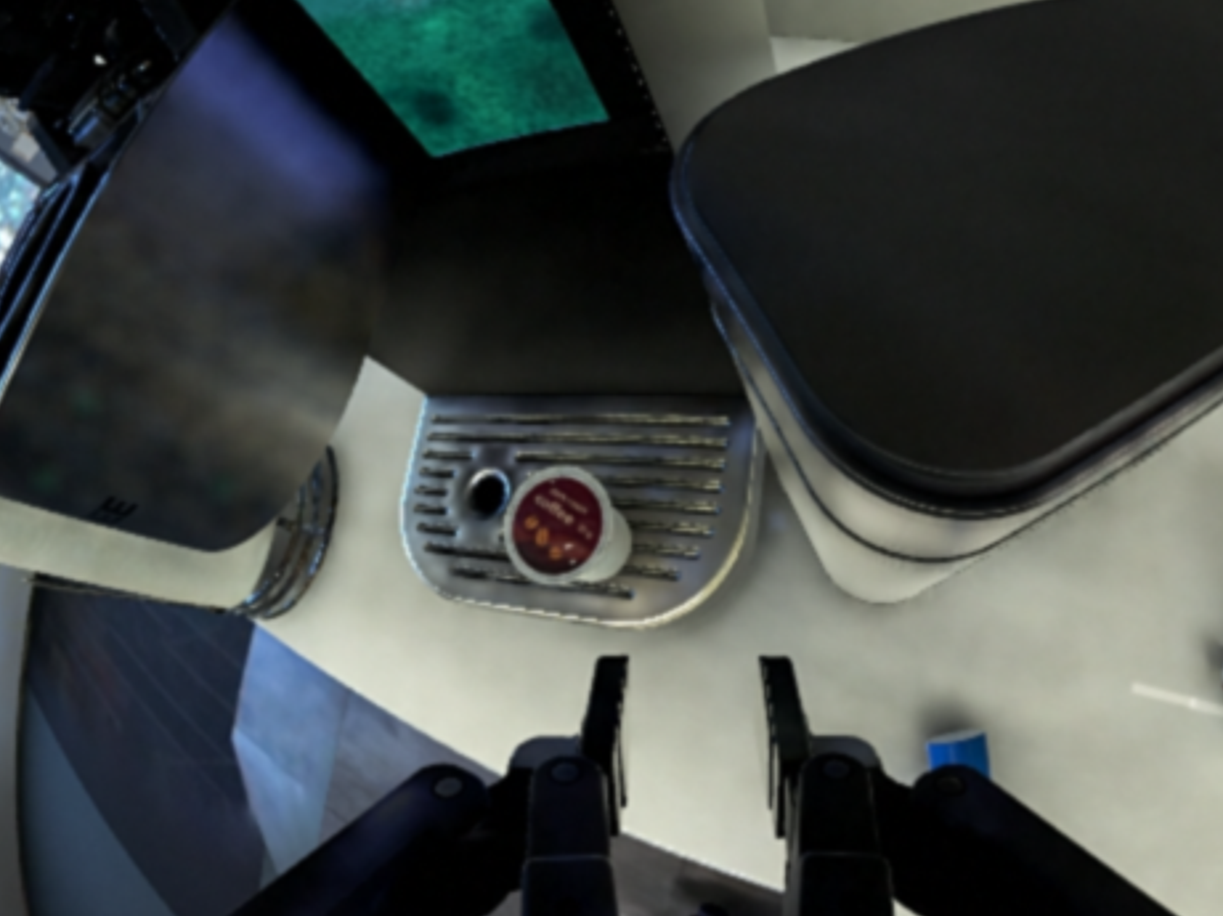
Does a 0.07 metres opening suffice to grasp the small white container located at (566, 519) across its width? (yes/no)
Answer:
yes
